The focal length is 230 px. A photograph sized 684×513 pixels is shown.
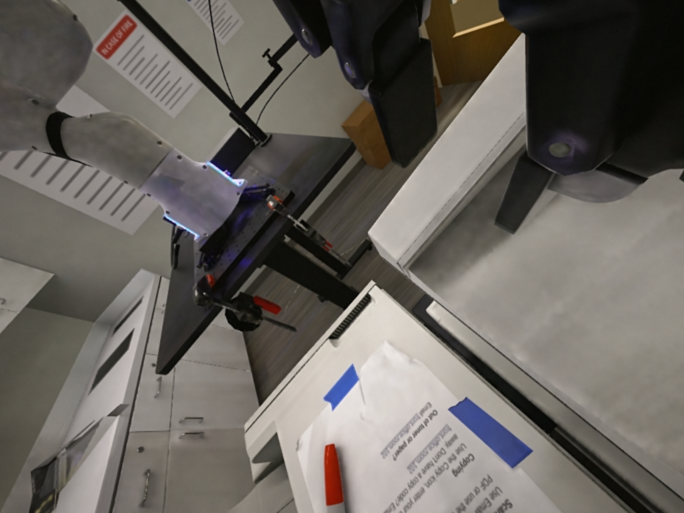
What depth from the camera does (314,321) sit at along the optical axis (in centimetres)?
180.0

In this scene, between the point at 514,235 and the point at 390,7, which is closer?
the point at 390,7

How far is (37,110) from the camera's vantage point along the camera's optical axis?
34.2cm

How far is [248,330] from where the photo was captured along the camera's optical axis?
0.60 meters

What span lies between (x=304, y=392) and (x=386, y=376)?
0.14 m

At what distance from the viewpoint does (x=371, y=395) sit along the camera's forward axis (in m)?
0.29

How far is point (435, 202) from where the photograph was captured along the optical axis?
11.7cm

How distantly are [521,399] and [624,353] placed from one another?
314 mm

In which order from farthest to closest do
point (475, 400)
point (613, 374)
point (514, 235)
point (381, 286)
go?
point (381, 286) → point (475, 400) → point (514, 235) → point (613, 374)

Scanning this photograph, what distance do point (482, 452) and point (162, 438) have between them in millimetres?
1451

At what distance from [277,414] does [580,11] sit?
1.518 ft

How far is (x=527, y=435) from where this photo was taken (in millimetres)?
195

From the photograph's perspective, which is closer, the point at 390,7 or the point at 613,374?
the point at 390,7

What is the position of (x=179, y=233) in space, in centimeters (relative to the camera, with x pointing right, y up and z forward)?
(-41.8, 6.2, 60.0)

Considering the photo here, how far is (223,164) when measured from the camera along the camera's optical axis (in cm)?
92.9

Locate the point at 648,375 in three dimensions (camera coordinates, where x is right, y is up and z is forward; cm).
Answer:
(10.7, -4.1, 7.5)

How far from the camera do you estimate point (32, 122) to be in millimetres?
337
